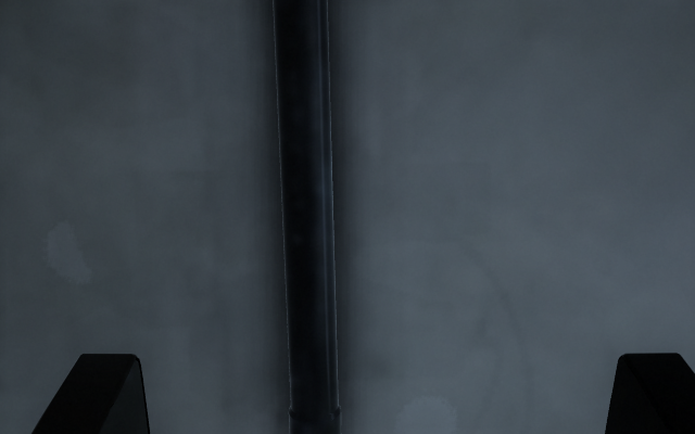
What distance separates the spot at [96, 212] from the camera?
About 14.6 cm.

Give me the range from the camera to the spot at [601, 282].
About 15.7 cm.

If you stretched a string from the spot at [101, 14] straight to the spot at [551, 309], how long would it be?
About 11.0 cm.

